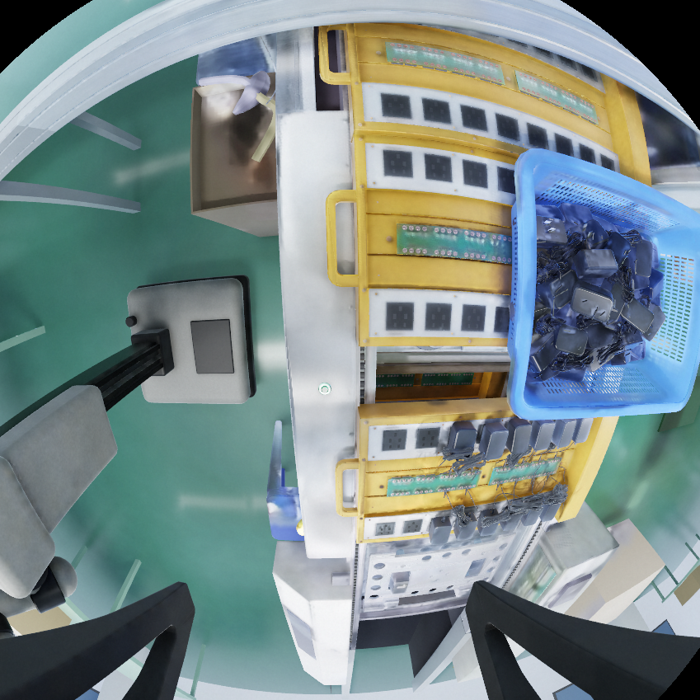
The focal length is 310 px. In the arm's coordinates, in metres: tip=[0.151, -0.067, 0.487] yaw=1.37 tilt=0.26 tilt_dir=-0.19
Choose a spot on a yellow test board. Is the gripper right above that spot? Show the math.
Yellow test board: pixel (431, 258)
Where the gripper would land: (326, 325)
Gap right in the image ≈ 0.147 m
Gap up in the image ≈ 0.106 m
Image right, in the arm's axes = (cos(yaw), sin(yaw)) = (cos(1.37), sin(1.37)) = (0.199, 0.980)
Image up, in the arm's axes = (-sin(yaw), cos(yaw)) = (-0.980, 0.199)
Move = gap right · image right + gap up · image up = 0.147 · (0.199, 0.980) + 0.106 · (-0.980, 0.199) = (-0.075, 0.165) m
Goal = tip + move = (0.151, -0.067) + (-0.075, 0.165) = (0.076, 0.098) m
Length of the move = √((-0.075)² + 0.165²) = 0.181 m
Lined up (within 0.02 m)? 0.181 ≥ 0.02, so no
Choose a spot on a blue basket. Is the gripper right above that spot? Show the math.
Blue basket: pixel (555, 340)
Where the gripper would land: (326, 325)
Gap right in the image ≈ 0.305 m
Gap up in the image ≈ 0.020 m, ignoring height (the point only appears below the landing spot because of the viewpoint)
Image right, in the arm's axes = (cos(yaw), sin(yaw)) = (cos(1.37), sin(1.37)) = (0.199, 0.980)
Image up, in the arm's axes = (-sin(yaw), cos(yaw)) = (-0.980, 0.199)
Move = gap right · image right + gap up · image up = 0.305 · (0.199, 0.980) + 0.020 · (-0.980, 0.199) = (0.041, 0.303) m
Goal = tip + move = (0.151, -0.067) + (0.041, 0.303) = (0.192, 0.236) m
Length of the move = √(0.041² + 0.303²) = 0.306 m
Lined up (within 0.02 m)? 0.306 ≥ 0.02, so no
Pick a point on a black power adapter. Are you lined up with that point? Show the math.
Black power adapter: pixel (547, 298)
Where the gripper would land: (326, 325)
Gap right in the image ≈ 0.281 m
Gap up in the image ≈ 0.075 m
Image right, in the arm's axes = (cos(yaw), sin(yaw)) = (cos(1.37), sin(1.37)) = (0.199, 0.980)
Image up, in the arm's axes = (-sin(yaw), cos(yaw)) = (-0.980, 0.199)
Move = gap right · image right + gap up · image up = 0.281 · (0.199, 0.980) + 0.075 · (-0.980, 0.199) = (-0.018, 0.290) m
Goal = tip + move = (0.151, -0.067) + (-0.018, 0.290) = (0.133, 0.223) m
Length of the move = √((-0.018)² + 0.290²) = 0.291 m
Lined up (within 0.02 m)? 0.291 ≥ 0.02, so no
